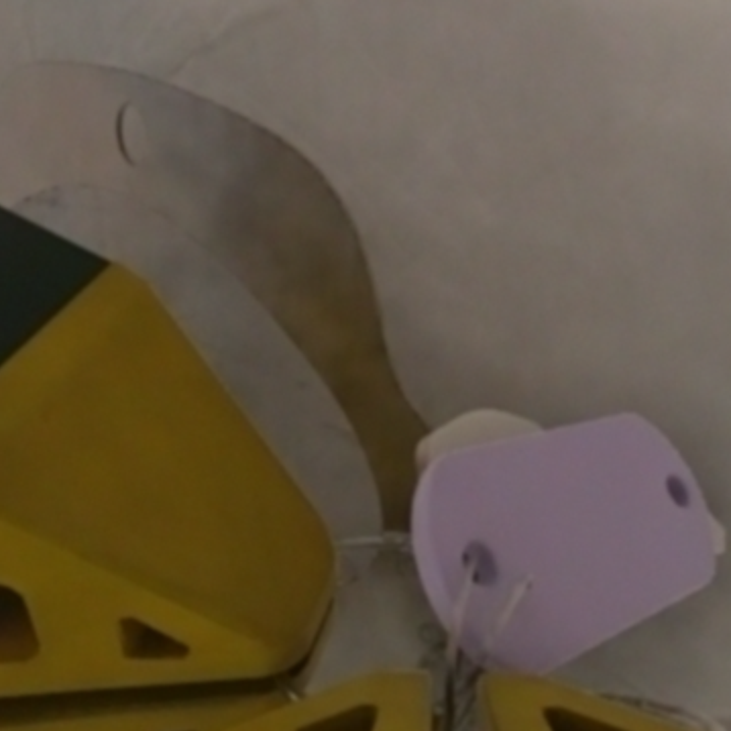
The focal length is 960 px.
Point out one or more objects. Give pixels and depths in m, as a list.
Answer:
- keys (536,514): 0.098 m

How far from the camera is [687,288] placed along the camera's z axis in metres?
0.160

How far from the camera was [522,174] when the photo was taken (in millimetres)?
174

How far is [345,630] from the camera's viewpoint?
122 millimetres

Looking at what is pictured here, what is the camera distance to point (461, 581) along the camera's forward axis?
8.7 centimetres

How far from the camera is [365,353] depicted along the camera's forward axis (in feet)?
0.349

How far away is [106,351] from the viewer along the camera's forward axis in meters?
0.092

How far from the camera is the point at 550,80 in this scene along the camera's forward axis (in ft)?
0.568

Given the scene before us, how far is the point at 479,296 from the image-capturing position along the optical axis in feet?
0.578

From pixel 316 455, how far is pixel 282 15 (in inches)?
3.68

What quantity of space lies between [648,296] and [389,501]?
7.6 cm

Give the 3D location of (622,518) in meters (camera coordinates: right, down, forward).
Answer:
(0.028, 0.016, 0.107)

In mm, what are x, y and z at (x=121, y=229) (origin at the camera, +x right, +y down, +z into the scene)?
(-54, -31, 215)
